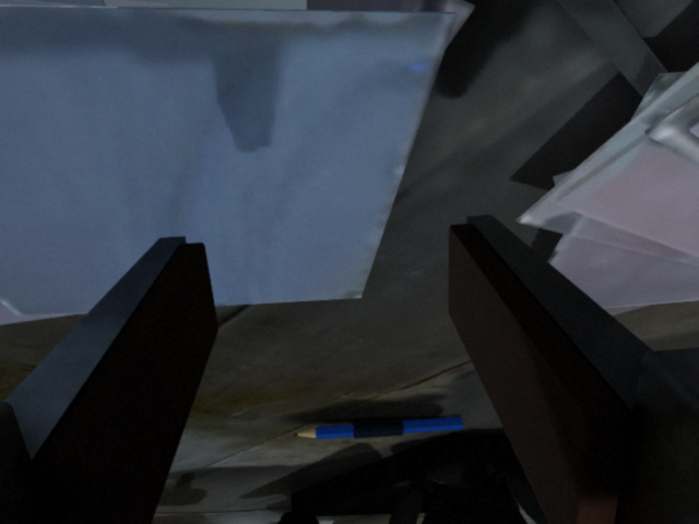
Is it the blue pencil located at <352, 428> or pixel <56, 140> that's farther from the camera?
the blue pencil located at <352, 428>
Using depth, how far is pixel <476, 492> from the blue pencil located at <352, 428>?
115mm
Quick one: depth of pixel <64, 105>?
105mm
Farther one, pixel <59, 384> or pixel <279, 124>?
pixel <279, 124>
Need the farther of pixel <476, 492> and pixel <98, 248> from the camera.
pixel <476, 492>
Could you work out the distance between pixel <667, 188> and pixel <98, 248>?
150mm
From this vantage point, how far off is pixel <667, 188>?
140mm
